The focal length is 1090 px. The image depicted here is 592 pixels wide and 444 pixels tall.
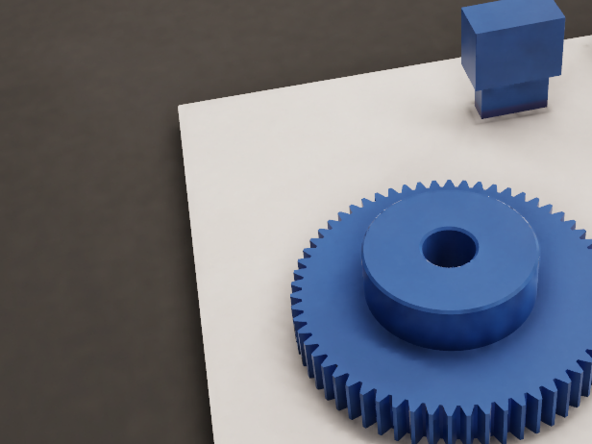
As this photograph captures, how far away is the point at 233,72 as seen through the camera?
0.999ft

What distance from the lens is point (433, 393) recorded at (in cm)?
19.7

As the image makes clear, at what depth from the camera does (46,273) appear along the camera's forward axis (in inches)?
9.95

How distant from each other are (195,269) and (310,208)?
3.1 cm

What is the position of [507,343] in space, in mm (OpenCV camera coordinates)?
(39, 22, 203)

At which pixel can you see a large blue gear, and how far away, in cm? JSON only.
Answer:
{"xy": [455, 264], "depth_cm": 21.9}

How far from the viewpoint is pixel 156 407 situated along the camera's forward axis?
22.1 centimetres

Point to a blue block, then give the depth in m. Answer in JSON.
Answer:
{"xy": [499, 38], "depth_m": 0.250}

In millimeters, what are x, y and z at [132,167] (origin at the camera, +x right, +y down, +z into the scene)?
(-42, -14, 278)

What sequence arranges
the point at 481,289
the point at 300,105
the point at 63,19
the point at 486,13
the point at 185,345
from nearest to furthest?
the point at 481,289 → the point at 185,345 → the point at 486,13 → the point at 300,105 → the point at 63,19

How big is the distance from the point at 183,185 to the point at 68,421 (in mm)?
72

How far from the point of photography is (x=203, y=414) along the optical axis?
21.9cm

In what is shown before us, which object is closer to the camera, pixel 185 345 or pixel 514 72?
pixel 185 345

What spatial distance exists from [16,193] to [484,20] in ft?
0.404

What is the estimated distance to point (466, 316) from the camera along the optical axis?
0.197 metres

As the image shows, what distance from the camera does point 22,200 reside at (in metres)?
0.273

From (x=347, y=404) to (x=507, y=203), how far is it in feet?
0.190

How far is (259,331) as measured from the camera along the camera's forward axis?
0.738 feet

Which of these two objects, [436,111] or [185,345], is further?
[436,111]
